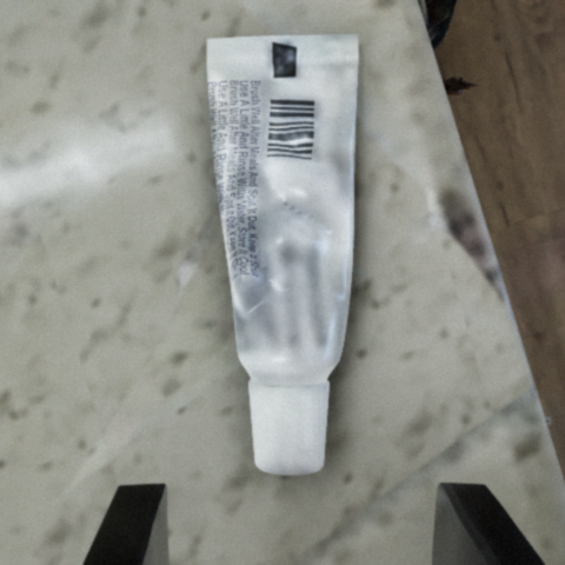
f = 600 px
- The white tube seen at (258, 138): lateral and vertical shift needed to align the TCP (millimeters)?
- Left by 6 mm, then up by 64 mm.
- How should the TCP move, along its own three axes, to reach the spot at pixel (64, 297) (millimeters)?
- Left by 55 mm, then up by 25 mm, then forward by 62 mm.
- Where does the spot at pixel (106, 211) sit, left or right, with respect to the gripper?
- Left.
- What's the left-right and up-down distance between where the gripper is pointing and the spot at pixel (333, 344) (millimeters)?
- Right by 10 mm, then up by 19 mm.
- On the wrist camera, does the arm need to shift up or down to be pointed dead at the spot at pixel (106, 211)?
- Up.
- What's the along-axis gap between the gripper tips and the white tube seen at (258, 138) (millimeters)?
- 59 mm.
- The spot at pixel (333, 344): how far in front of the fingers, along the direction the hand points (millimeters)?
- 40 mm.
